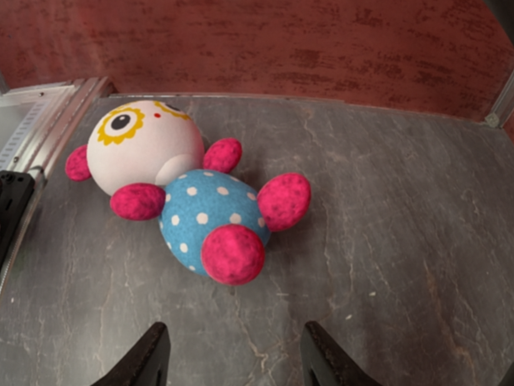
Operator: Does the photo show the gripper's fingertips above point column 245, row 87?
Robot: no
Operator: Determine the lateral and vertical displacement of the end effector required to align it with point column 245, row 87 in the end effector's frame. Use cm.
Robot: 1.7 right, then 7.6 up
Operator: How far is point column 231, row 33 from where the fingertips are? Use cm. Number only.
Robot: 34.6
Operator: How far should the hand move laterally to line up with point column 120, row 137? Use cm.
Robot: 8.5 left
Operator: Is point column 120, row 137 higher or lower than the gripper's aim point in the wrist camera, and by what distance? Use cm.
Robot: 4.8 up
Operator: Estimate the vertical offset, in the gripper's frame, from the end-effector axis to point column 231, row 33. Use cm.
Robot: 15.1 up
